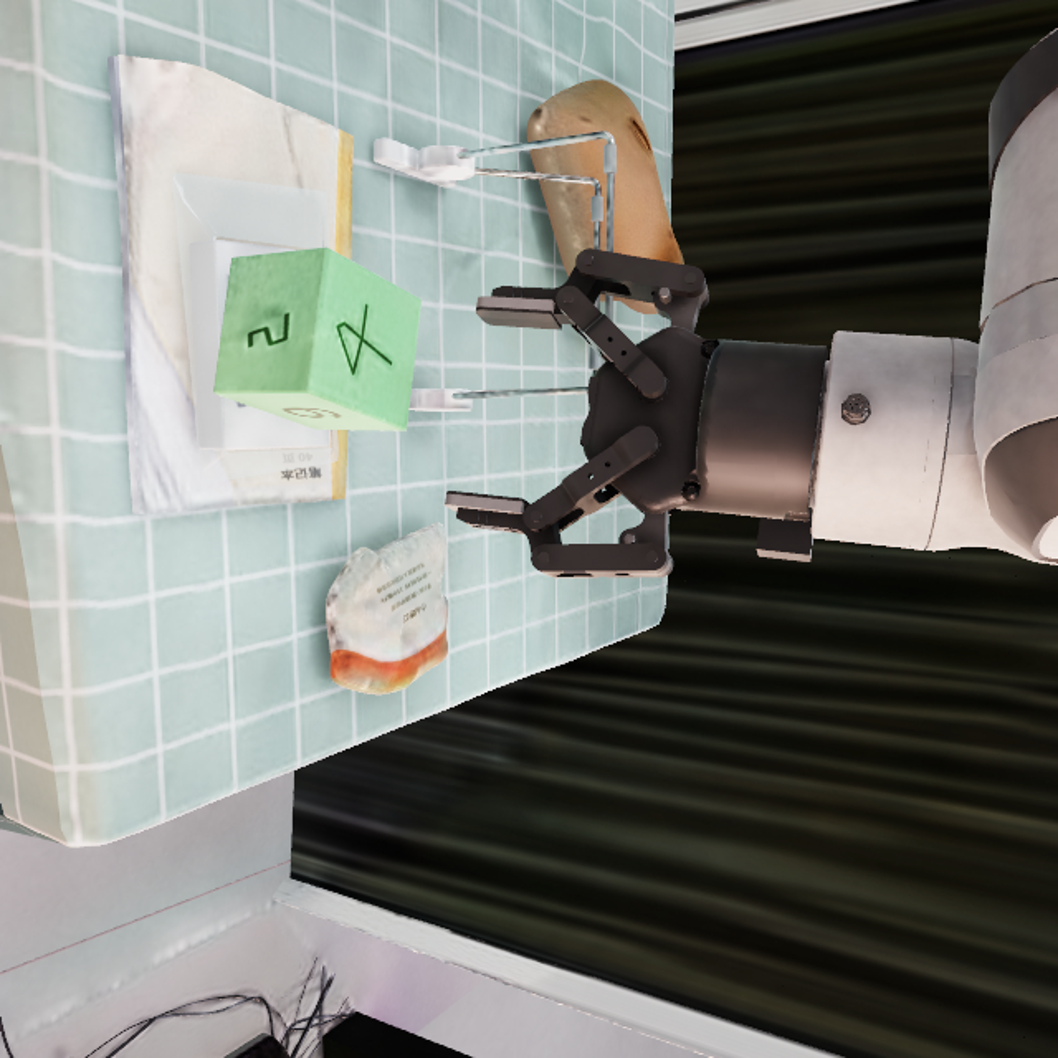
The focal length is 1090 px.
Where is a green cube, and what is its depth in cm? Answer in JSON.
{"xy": [344, 328], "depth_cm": 50.6}
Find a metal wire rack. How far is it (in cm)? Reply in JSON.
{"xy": [440, 159], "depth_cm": 65.2}
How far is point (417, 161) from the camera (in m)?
0.662
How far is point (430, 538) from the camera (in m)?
0.678
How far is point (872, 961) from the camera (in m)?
1.181
